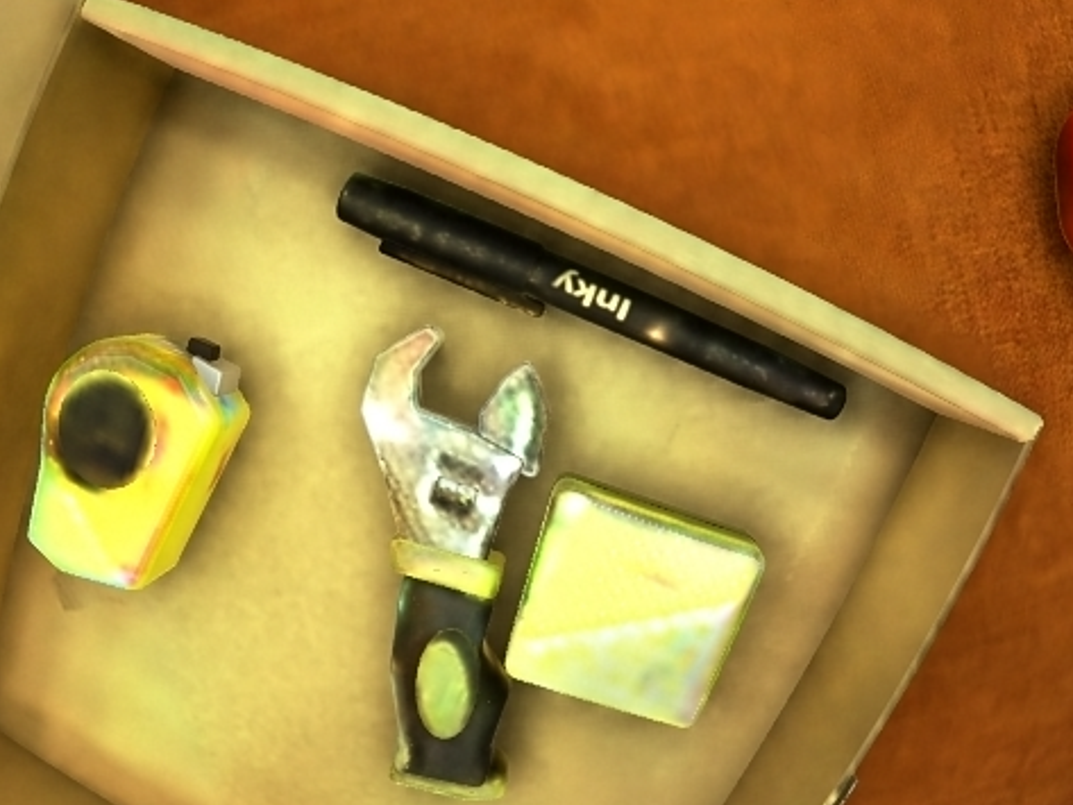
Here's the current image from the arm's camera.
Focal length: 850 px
the black capped marker at (500, 268) physical width:
1.7 centimetres
the pale yellow-green block at (647, 649) physical width:
5.4 centimetres
the black capped marker at (500, 268) length:
5.1 centimetres
d(the yellow tape measure at (128, 434), the stubby wrench at (438, 465)):
8.0 centimetres
